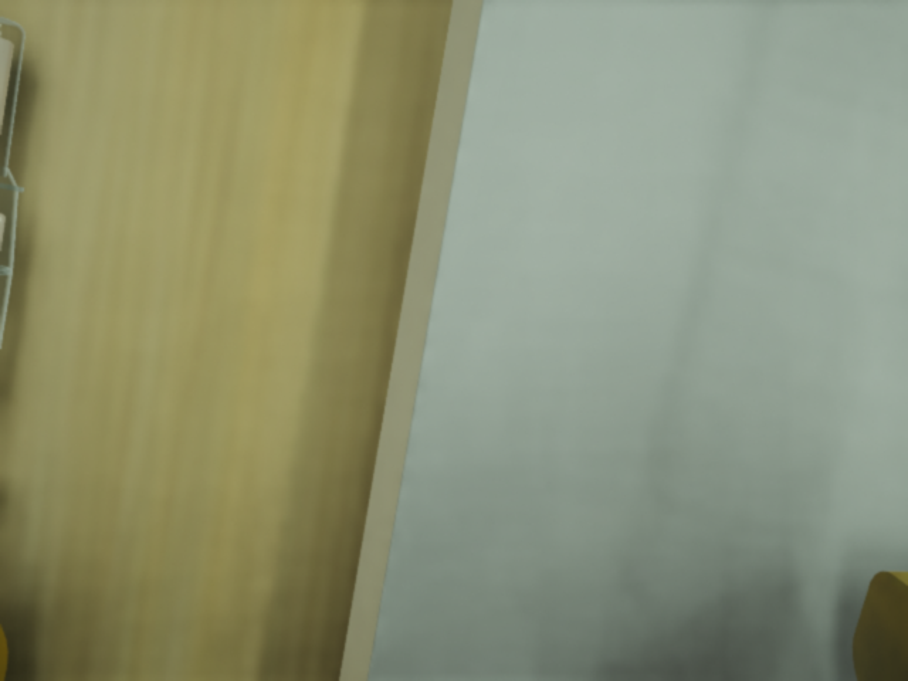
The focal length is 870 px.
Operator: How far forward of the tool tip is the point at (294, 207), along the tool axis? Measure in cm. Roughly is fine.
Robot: 3 cm.
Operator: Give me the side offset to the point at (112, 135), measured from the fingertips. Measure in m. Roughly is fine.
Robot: Left: 0.04 m.
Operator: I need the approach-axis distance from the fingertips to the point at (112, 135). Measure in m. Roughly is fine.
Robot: 0.03 m.
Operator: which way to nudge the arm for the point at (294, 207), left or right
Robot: Left.
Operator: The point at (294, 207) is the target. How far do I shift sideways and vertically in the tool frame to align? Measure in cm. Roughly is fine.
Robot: Left: 2 cm, then up: 3 cm.
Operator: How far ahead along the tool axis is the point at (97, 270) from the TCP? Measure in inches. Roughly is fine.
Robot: 1 in.
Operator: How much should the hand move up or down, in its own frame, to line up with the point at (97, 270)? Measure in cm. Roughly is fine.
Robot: Up: 3 cm.
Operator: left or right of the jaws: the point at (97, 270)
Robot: Left.
